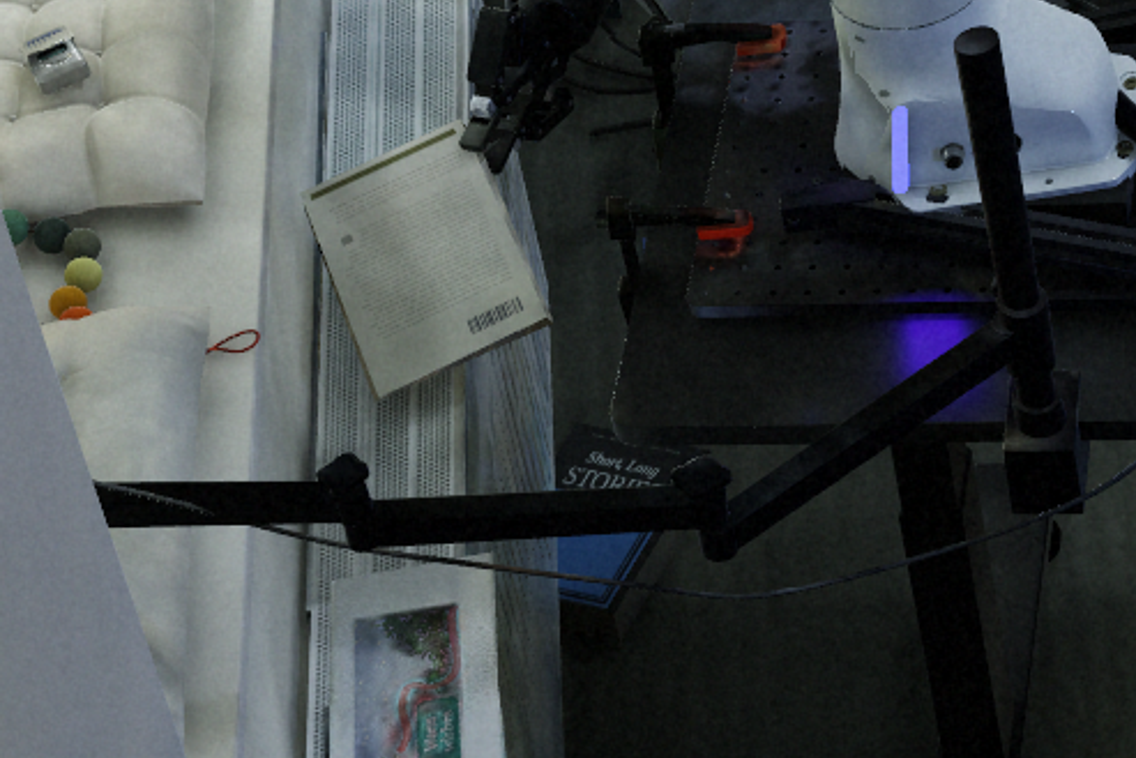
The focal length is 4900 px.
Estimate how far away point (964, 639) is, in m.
3.846
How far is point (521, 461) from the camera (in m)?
4.008
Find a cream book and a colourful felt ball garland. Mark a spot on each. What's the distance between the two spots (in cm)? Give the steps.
Cream book: at (395, 226), depth ≈ 373.5 cm
Colourful felt ball garland: at (79, 273), depth ≈ 352.3 cm
Gap across the image ≈ 21.7 cm
Depth gap = 373.5 - 352.3 = 21.2 cm
Total distance = sqrt(gap across the image^2 + depth gap^2) = sqrt(21.7^2 + 21.2^2) = 30.3 cm
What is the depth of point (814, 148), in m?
3.517
